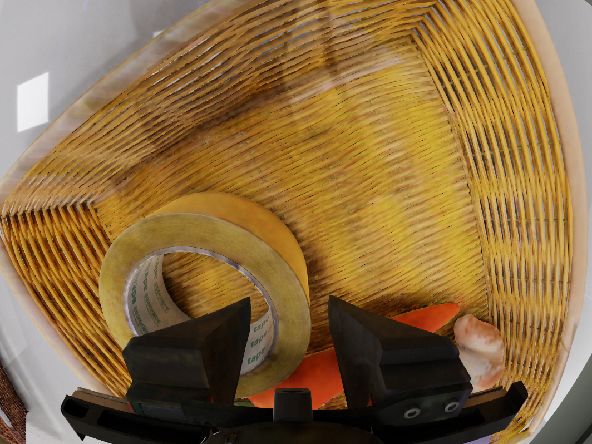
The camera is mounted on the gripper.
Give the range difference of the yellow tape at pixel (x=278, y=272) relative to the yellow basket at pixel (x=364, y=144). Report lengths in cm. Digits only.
-3
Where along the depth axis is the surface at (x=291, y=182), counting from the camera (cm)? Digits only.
16
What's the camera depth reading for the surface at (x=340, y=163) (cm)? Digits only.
16
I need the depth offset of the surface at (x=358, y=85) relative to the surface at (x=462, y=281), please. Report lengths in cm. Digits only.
-3
